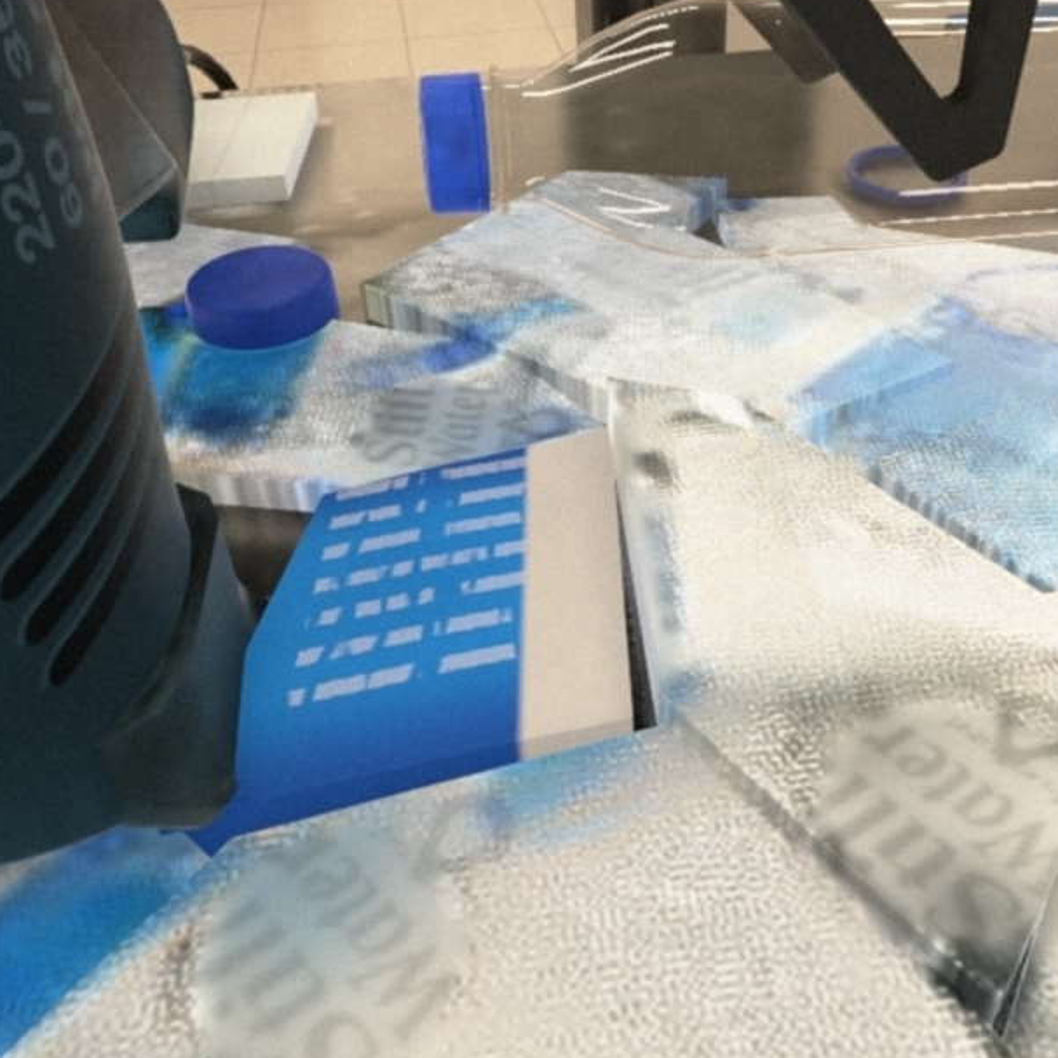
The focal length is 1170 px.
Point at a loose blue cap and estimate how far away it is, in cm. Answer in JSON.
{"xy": [276, 286], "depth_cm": 23.3}
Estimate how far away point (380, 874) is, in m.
0.130
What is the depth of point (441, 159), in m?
0.230
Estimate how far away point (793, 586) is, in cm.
16.3
